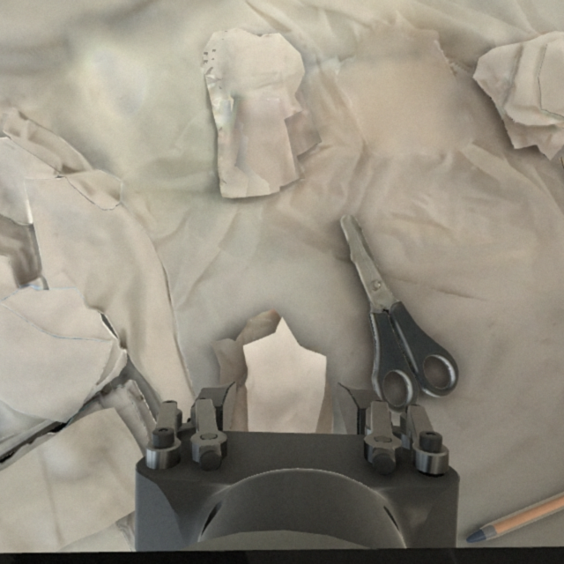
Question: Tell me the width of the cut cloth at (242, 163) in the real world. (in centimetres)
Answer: 4.9 centimetres or so.

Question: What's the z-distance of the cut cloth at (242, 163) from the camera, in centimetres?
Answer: Approximately 28.6 centimetres.

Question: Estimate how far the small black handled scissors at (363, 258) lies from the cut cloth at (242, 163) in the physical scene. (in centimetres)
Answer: I'd say 10.3 centimetres.

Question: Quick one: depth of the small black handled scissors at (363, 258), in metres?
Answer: 0.280 metres from the camera.

